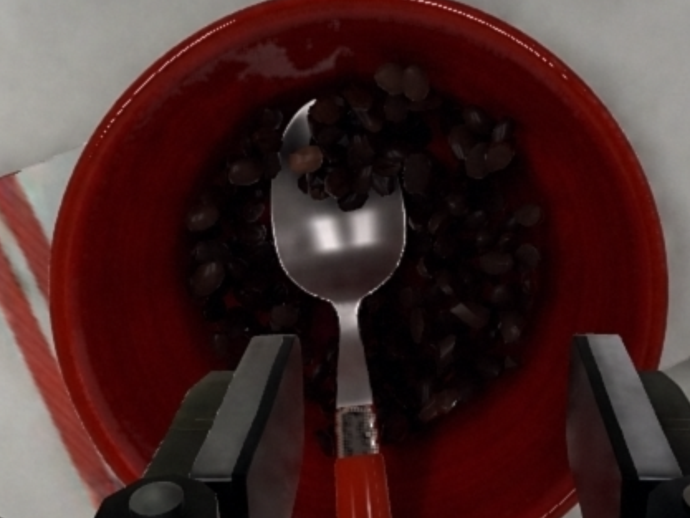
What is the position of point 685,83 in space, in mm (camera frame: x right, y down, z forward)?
(109, -56, 285)

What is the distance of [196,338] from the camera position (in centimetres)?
30.1

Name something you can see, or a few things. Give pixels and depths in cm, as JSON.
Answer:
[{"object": "beans", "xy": [434, 398], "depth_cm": 29.3}, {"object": "red handled spoon", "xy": [313, 254], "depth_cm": 29.4}]

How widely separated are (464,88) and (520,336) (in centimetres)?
8.0

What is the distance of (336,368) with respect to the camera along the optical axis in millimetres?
292

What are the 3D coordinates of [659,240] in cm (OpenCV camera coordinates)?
(8.3, -0.5, 23.8)

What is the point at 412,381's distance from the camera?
309 millimetres

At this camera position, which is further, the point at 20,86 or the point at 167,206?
the point at 20,86

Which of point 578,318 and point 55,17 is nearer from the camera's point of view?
point 578,318

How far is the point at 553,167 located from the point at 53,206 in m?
0.16

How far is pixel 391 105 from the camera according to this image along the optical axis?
26.7cm

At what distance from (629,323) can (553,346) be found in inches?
1.54

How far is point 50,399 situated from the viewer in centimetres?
32.2

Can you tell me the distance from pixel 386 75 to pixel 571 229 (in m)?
0.07

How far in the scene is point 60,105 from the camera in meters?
0.31

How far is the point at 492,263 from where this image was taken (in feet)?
0.92

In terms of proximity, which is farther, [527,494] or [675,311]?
[675,311]

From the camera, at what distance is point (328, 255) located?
294 mm
